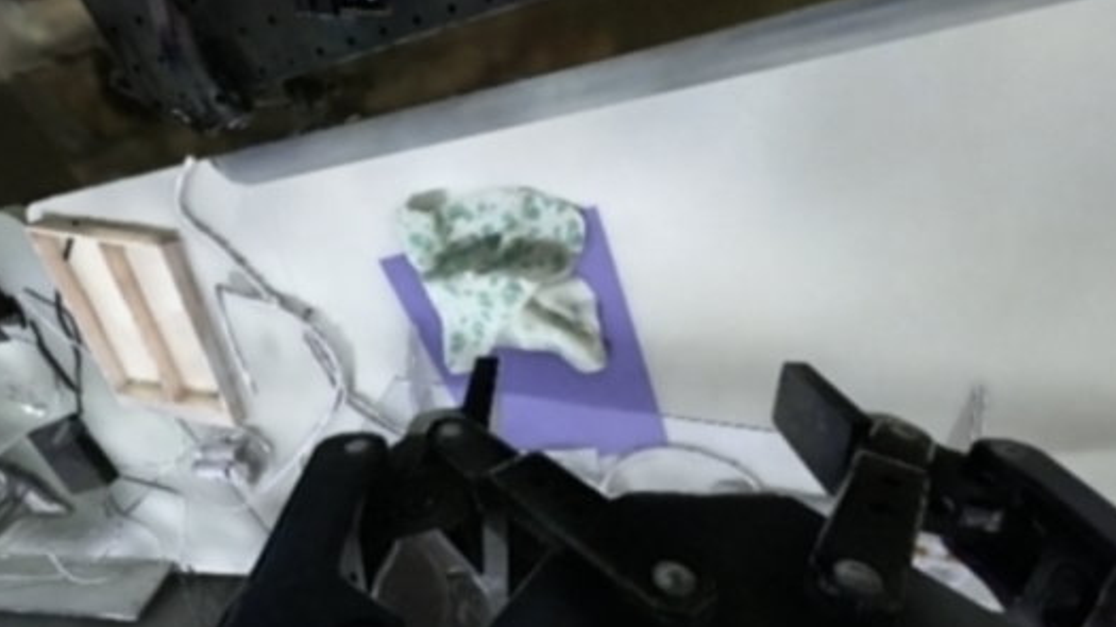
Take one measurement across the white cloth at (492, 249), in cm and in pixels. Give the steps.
Actual size ≈ 17.7 cm
Endpoints: (483, 193), (508, 346)
Size in pixels = √((508 - 483)² + (346 - 193)²) = 155 px
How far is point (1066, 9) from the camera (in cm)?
36.4
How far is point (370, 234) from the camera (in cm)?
57.4
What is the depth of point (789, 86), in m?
0.42
